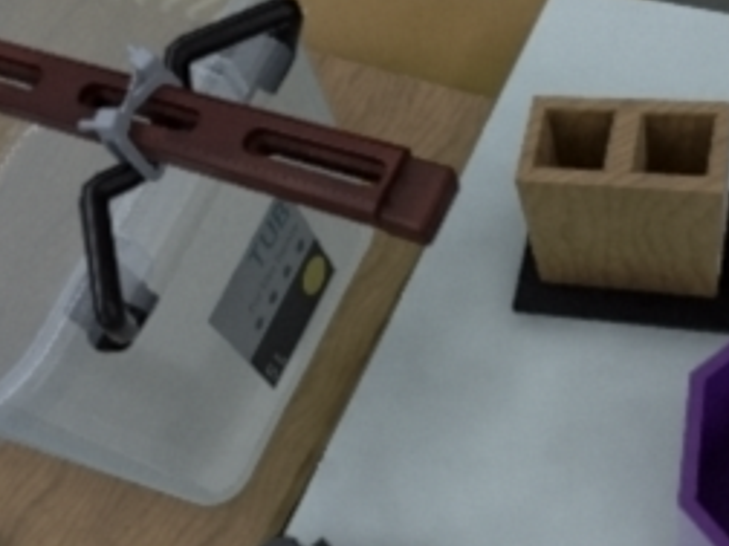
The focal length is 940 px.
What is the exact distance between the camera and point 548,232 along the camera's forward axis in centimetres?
31.2

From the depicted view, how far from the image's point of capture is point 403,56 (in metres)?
0.472

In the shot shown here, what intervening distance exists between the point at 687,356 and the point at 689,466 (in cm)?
10.0

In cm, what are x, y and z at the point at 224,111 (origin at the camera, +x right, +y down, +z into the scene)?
(-3.2, -3.6, 22.6)

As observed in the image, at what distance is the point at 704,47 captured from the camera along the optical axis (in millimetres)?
379

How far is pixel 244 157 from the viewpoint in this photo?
0.712ft

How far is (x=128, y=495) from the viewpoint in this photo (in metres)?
0.383

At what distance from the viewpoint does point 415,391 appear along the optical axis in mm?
343

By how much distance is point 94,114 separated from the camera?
0.238m

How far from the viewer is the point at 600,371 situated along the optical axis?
0.326m

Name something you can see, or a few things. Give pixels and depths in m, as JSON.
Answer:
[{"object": "caddy", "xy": [594, 235], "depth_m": 0.306}]

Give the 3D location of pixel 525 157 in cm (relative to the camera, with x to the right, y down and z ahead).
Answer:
(5.0, -3.5, 29.3)
